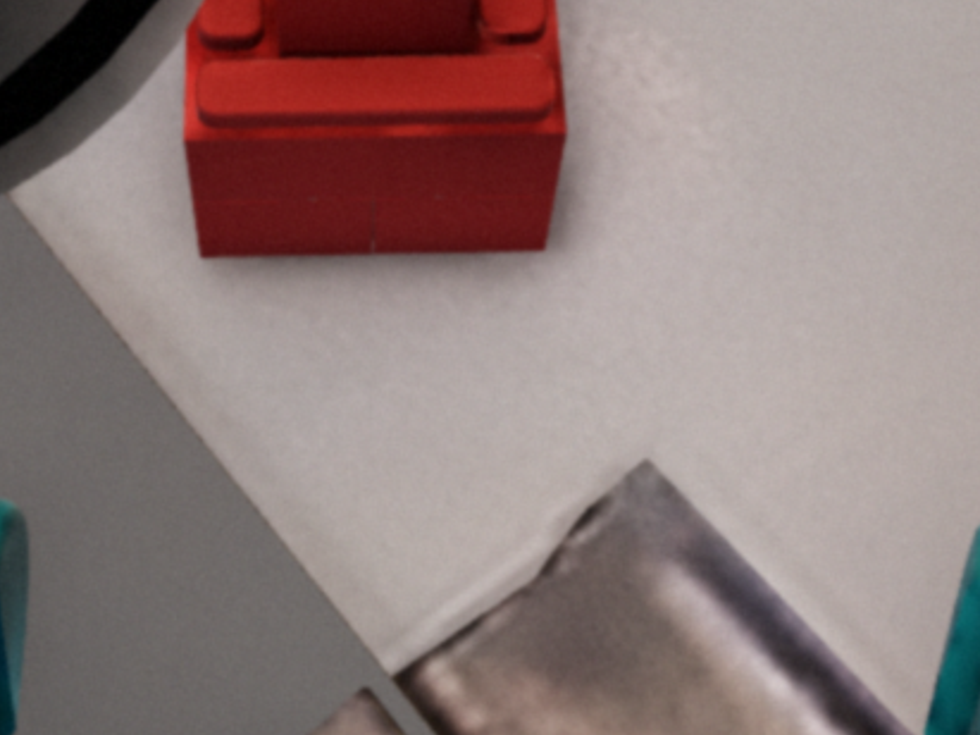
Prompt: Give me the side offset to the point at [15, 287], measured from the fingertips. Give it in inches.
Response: left: 1.0 inches

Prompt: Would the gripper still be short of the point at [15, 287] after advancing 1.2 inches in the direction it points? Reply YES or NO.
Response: YES

